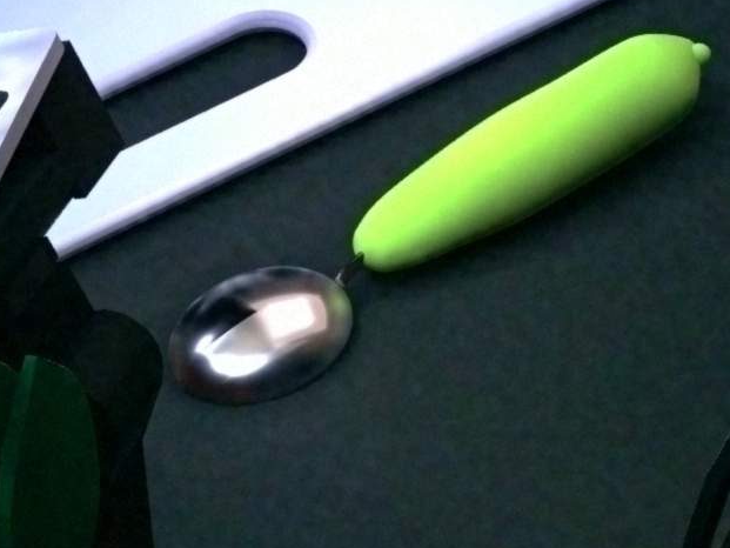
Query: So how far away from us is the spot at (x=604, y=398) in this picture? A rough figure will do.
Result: The depth is 96 cm.
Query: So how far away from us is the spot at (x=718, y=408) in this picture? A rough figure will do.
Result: The depth is 95 cm.
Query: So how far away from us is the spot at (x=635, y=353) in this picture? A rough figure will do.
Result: The depth is 97 cm.
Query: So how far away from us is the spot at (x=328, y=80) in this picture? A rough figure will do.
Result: The depth is 104 cm.
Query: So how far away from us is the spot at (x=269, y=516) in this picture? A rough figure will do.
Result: The depth is 94 cm.
